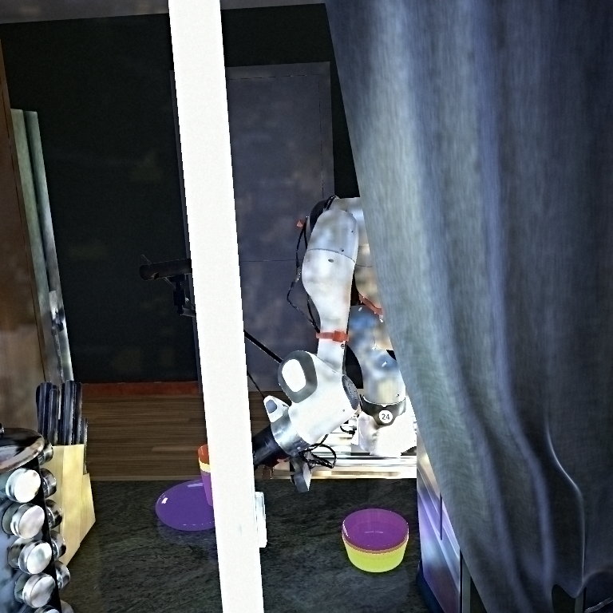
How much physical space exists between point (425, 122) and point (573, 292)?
0.264 metres

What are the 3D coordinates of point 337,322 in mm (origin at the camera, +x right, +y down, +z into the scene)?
(67, 34, 1460)

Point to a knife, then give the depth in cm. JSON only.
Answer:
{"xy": [45, 399], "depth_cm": 126.5}

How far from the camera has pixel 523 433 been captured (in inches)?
33.57

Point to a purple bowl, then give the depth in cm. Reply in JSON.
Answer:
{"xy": [361, 525], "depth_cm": 126.0}

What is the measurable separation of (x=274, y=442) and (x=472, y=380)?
600mm

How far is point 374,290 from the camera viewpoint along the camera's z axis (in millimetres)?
1639

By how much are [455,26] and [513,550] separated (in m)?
0.683

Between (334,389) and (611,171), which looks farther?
(334,389)

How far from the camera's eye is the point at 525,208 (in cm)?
78.1

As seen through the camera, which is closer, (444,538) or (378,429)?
(444,538)

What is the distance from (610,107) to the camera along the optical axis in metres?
0.739

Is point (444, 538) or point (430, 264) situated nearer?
point (430, 264)

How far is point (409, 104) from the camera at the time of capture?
726 millimetres

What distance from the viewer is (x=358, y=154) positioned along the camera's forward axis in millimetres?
745

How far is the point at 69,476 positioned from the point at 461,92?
0.978 m

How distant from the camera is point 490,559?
0.922 m

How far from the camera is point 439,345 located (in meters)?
0.782

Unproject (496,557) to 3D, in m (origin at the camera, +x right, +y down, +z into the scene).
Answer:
(0.259, 0.341, 0.911)
